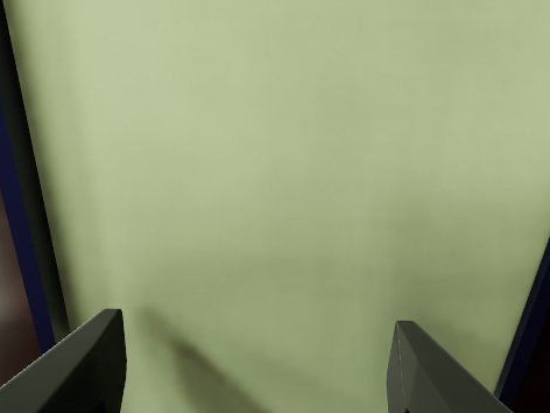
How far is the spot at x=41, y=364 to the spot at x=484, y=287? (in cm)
7 centimetres.
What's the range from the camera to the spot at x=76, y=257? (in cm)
12 centimetres.
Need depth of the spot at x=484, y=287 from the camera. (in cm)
12 centimetres.
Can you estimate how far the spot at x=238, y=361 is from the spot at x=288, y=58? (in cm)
6 centimetres.
